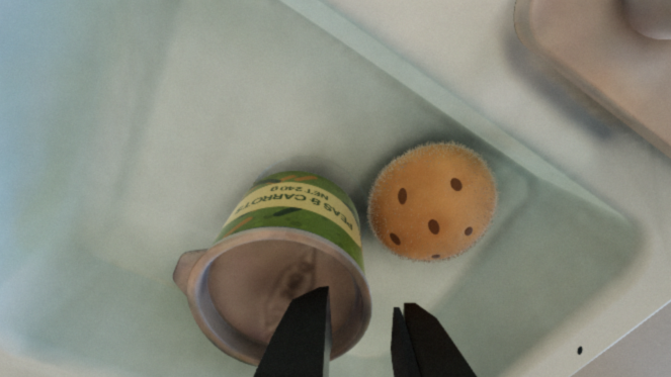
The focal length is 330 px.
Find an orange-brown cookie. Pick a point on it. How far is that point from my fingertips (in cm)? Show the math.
Where the fingertips would meet: at (361, 321), depth ≈ 11.3 cm
Orange-brown cookie: at (448, 216), depth ≈ 13.2 cm
Forward = object depth - fingertip depth = 13.2 - 11.3 = 1.9 cm
Right of the fingertips ≈ 3.6 cm
Down from the fingertips ≈ -3.6 cm
Distance = √(forward² + right² + down²) = √(1.9² + 3.6² + (-3.6)²) = 5.4 cm
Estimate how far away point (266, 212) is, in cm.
11.4
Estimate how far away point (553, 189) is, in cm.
14.8
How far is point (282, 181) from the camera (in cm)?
14.1
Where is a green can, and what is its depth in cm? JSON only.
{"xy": [258, 206], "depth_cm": 12.1}
